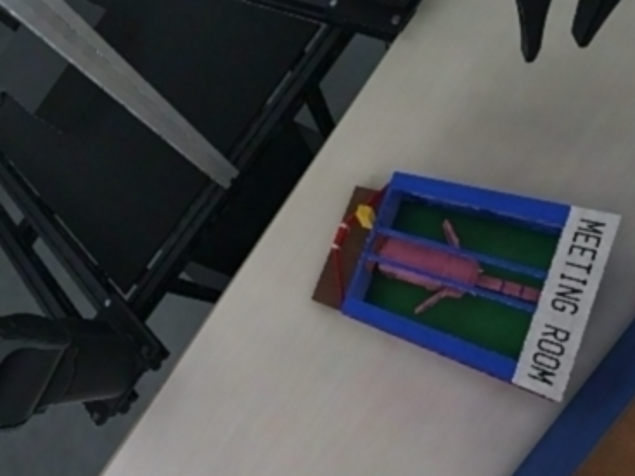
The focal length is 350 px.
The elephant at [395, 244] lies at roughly 326mm from the camera.
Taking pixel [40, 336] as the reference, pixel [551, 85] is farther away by 118mm.
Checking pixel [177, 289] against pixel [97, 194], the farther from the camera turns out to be pixel [177, 289].
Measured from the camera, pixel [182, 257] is 486mm away.
